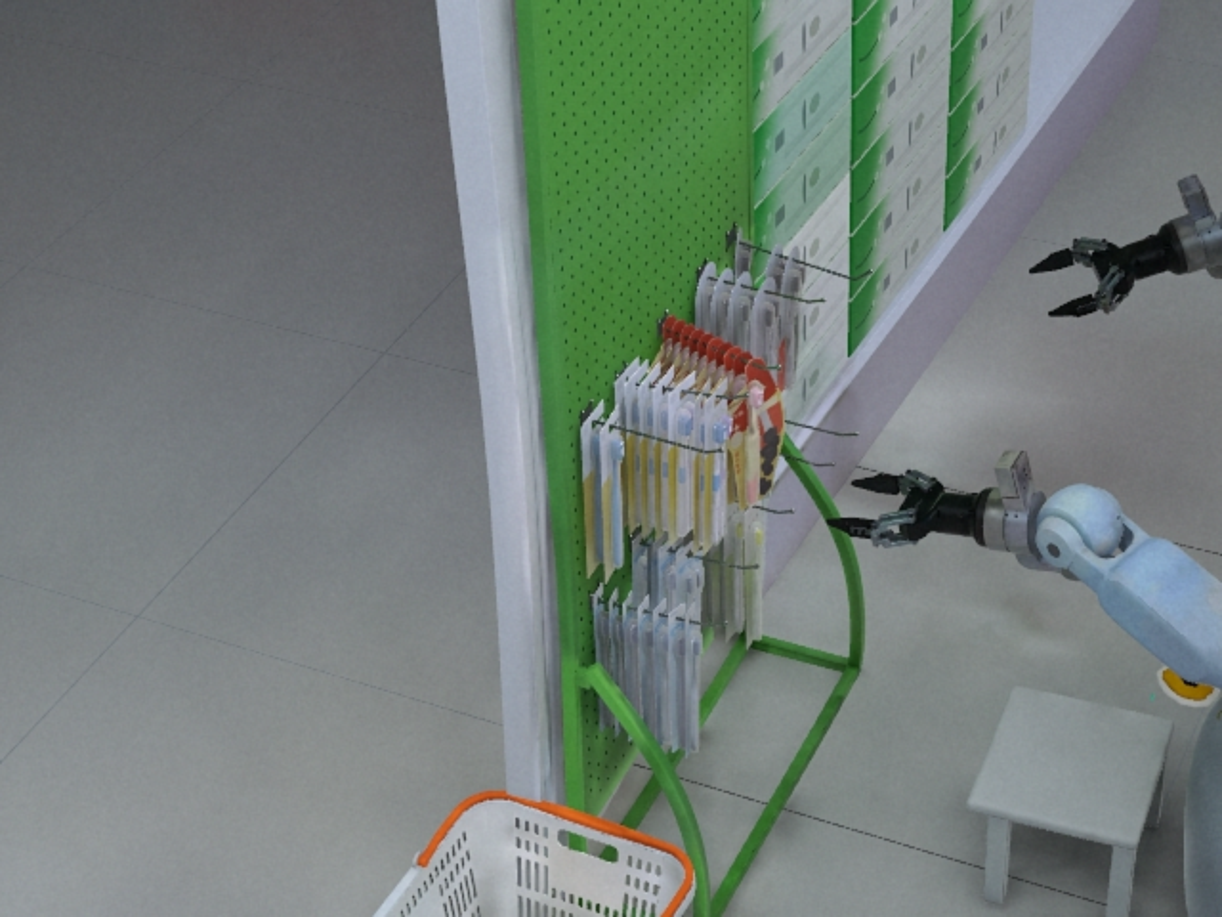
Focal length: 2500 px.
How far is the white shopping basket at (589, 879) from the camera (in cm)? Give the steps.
Physical span ≈ 34.3 cm
Edges: (416, 853), (683, 853)
Apparent span = 683 − 416 = 267 px
Distance from the camera = focal length × physical span / apparent span = 2500 × 34.3 / 267 = 321.2 cm
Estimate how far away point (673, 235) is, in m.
3.17
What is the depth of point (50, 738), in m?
3.78
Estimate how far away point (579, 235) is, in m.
2.90
